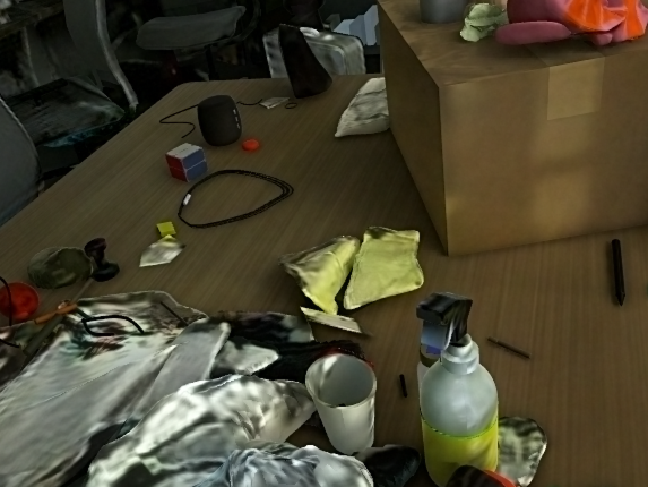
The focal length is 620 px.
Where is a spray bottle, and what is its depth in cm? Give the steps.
Pixel: (473, 433)
Opposite edges: (421, 422), (497, 422)
Size in the image = 497 - 421 = 76 px
True size ~ 6.6 cm
Distance from the camera = focal length * true size / size in the image = 620 * 6.6 / 76 = 53.8 cm
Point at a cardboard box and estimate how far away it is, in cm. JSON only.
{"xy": [491, 176], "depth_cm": 82.7}
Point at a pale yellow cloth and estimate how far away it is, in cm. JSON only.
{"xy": [380, 274], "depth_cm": 82.8}
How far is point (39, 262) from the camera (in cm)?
102.0
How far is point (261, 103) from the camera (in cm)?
152.0
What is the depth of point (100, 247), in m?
0.982
